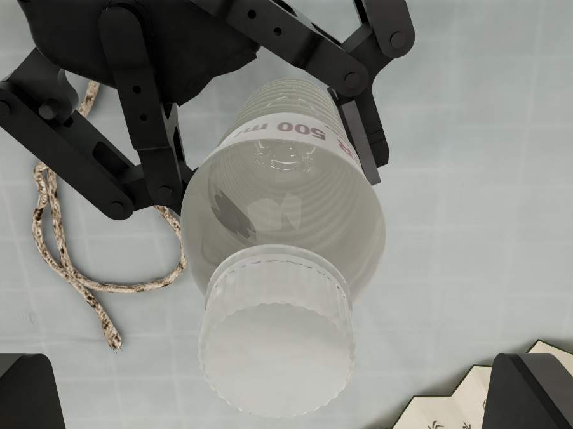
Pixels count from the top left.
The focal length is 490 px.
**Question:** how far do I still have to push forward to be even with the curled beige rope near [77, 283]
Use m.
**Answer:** Approx. 0.237 metres

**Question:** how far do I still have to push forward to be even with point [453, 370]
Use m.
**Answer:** Approx. 0.241 metres

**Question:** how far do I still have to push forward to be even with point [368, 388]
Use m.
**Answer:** Approx. 0.241 metres

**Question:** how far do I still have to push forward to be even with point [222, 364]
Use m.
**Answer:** Approx. 0.013 metres

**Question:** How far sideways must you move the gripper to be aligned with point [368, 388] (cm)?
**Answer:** 5.5 centimetres to the right

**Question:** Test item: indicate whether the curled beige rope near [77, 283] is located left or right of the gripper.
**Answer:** Left

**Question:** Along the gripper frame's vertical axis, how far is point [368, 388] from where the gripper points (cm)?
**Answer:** 18.4 centimetres down

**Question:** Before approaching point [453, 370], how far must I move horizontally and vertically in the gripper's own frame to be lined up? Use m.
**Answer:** 0.117 metres to the right, 0.168 metres down

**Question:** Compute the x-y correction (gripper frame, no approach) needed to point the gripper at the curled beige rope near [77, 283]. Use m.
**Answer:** 0.148 metres to the left, 0.094 metres down

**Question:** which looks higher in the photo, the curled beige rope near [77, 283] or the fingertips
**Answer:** The curled beige rope near [77, 283]

